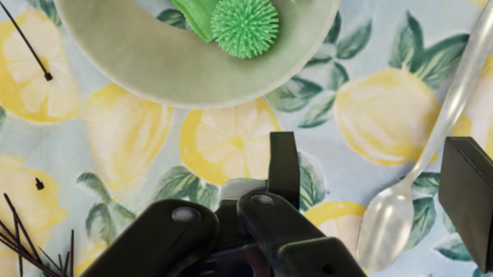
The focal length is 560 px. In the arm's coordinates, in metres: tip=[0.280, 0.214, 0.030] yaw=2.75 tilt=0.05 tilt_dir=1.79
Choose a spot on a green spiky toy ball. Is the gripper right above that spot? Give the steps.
Green spiky toy ball: at (244, 18)
Where the gripper would land: (315, 43)
Offset right in the picture ≈ -0.036 m
Offset up in the picture ≈ 0.008 m
Picture right, in the arm's axes = (cos(yaw), sin(yaw)) = (cos(2.75), sin(2.75)) = (-0.924, 0.382)
Picture up, in the arm's axes = (-sin(yaw), cos(yaw)) = (-0.382, -0.924)
Move = offset right × picture right + offset up × picture up = -0.036 × (-0.924, 0.382) + 0.008 × (-0.382, -0.924) = (0.030, -0.021) m
New position = tip + move = (0.280, 0.214) + (0.030, -0.021) = (0.310, 0.193) m
Distance to move = √(0.030² + (-0.021)²) = 0.037 m
Lined up (within 0.02 m)? 0.037 ≥ 0.02, so no
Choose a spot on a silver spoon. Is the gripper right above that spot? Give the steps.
Silver spoon: at (386, 245)
Where the gripper would land: (315, 43)
Offset right in the picture ≈ 0.063 m
Offset up in the picture ≈ -0.166 m
Picture right, in the arm's axes = (cos(yaw), sin(yaw)) = (cos(2.75), sin(2.75)) = (-0.924, 0.382)
Picture up, in the arm's axes = (-sin(yaw), cos(yaw)) = (-0.382, -0.924)
Move = offset right × picture right + offset up × picture up = 0.063 × (-0.924, 0.382) + (-0.166) × (-0.382, -0.924) = (0.005, 0.177) m
New position = tip + move = (0.280, 0.214) + (0.005, 0.177) = (0.285, 0.391) m
Distance to move = √(0.005² + 0.177²) = 0.177 m
Lined up (within 0.02 m)? 0.177 ≥ 0.02, so no
